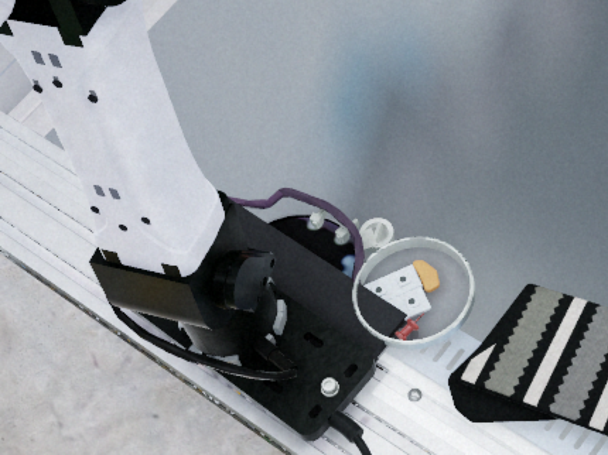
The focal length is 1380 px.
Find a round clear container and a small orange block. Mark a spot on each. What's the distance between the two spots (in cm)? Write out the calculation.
Round clear container: at (448, 320), depth ≈ 91.5 cm
Small orange block: at (430, 280), depth ≈ 92.9 cm
Difference across the image ≈ 2.8 cm
Depth difference = 92.9 - 91.5 = 1.4 cm
Total distance = √(difference across the image² + depth difference²) = √(2.8² + 1.4²) = 3.1 cm
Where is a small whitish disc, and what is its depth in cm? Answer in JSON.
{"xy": [373, 242], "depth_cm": 95.3}
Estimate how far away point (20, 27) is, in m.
0.653
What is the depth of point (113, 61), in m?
0.671
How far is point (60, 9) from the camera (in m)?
0.625
